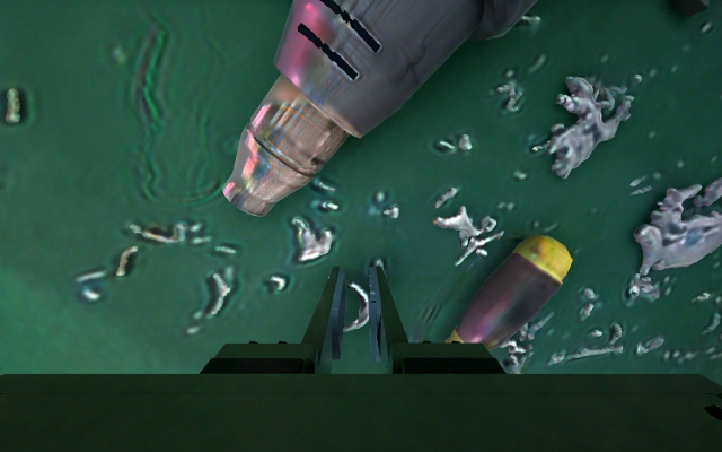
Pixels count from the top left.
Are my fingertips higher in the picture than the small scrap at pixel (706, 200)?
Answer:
no
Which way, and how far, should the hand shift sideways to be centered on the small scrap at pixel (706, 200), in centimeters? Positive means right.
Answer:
19.0
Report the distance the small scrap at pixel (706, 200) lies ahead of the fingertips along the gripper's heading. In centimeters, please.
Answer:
0.7
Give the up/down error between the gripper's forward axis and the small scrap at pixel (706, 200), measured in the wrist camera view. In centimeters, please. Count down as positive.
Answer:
-4.7
